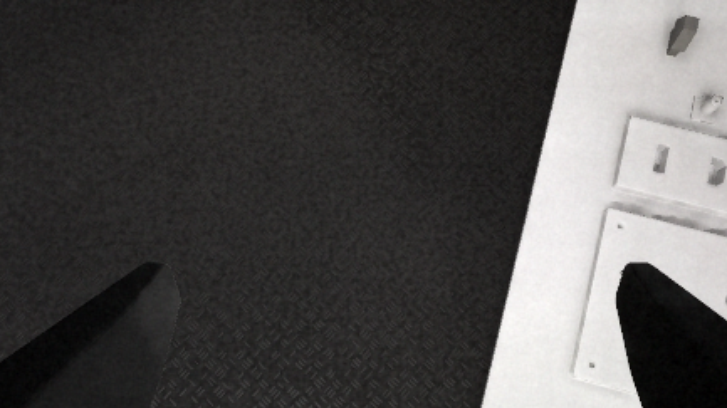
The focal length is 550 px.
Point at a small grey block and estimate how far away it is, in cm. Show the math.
Location: (677, 37)
Edges: (672, 55), (691, 17)
Apparent size = sqrt((691 - 672)**2 + (55 - 17)**2) = 42 px
Physical size ~ 2.7 cm
Distance from the camera = focal length * physical size / apparent size = 550 * 2.7 / 42 = 35.4 cm
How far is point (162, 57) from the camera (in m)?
0.39
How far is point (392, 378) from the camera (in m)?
0.35
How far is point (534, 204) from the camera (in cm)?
36.2
